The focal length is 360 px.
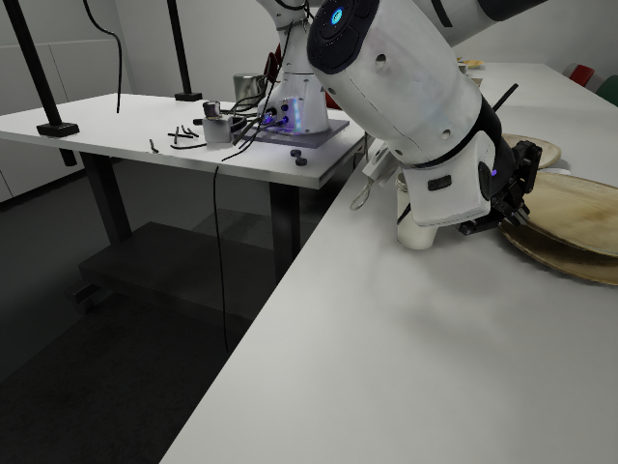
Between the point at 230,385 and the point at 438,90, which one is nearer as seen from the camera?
the point at 438,90

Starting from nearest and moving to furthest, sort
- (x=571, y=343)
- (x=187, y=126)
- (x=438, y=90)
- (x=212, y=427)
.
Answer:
(x=438, y=90) → (x=212, y=427) → (x=571, y=343) → (x=187, y=126)

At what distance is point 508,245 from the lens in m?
0.53

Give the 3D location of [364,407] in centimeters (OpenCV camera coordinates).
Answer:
(4.8, 15.2, 31.2)

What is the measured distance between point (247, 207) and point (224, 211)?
0.481 ft

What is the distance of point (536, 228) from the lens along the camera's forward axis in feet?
1.50

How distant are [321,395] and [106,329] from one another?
1.37 metres

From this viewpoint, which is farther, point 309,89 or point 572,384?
point 309,89

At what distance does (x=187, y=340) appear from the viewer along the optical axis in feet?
4.41

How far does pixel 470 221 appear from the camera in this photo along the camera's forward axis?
413 mm

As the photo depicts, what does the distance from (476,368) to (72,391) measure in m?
1.30

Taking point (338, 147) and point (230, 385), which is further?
point (338, 147)

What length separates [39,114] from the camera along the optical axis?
1221mm

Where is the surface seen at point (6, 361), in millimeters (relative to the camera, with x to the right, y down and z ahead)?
(-1076, 458, 1280)

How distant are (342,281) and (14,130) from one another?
3.658 feet

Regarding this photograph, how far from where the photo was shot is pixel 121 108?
4.240 feet

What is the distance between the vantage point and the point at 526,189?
16.29 inches

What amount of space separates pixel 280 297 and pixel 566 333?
1.023 feet

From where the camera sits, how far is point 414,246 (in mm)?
518

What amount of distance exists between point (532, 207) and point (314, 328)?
0.39 meters

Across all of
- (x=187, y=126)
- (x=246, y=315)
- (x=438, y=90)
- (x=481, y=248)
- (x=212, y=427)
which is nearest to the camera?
(x=438, y=90)

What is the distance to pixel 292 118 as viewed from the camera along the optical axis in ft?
3.01

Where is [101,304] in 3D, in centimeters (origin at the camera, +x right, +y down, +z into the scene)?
(-88.1, 30.6, 153.1)
